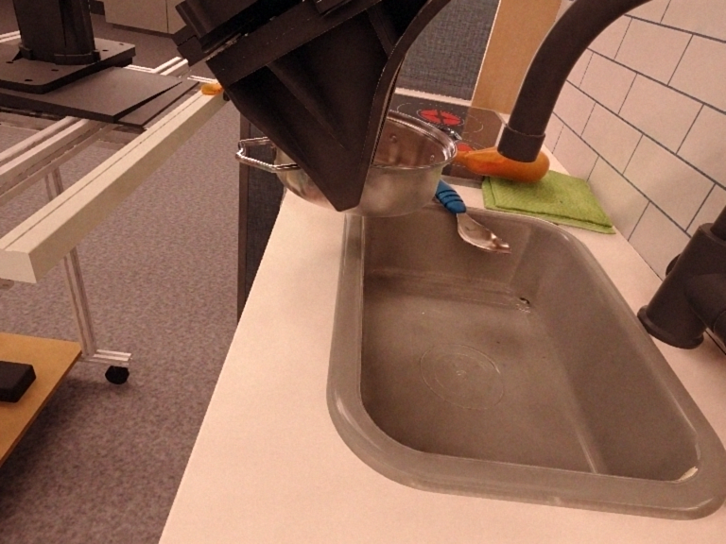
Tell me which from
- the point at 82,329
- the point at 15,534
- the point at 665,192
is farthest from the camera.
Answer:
the point at 82,329

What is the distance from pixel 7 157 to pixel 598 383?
41.8cm

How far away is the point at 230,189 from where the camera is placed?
5.651 ft

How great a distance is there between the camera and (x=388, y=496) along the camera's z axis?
0.171 metres

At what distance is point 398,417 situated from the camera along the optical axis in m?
0.276

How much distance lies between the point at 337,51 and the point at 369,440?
146 mm

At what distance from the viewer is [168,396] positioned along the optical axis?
37.42 inches

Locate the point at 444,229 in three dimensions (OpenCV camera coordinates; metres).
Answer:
(0.065, -0.033, 0.375)

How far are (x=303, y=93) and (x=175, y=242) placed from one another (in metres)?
1.330

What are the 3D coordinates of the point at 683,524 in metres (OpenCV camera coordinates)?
(0.123, 0.097, 0.181)

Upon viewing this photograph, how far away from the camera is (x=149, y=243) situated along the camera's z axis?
1.368 metres

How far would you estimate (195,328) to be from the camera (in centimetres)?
111.8

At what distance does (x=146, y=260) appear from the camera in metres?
1.300

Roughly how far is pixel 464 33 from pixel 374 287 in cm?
52.9

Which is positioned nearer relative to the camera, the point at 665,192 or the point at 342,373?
the point at 342,373

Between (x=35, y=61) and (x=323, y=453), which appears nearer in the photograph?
(x=323, y=453)

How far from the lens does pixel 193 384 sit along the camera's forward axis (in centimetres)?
98.3
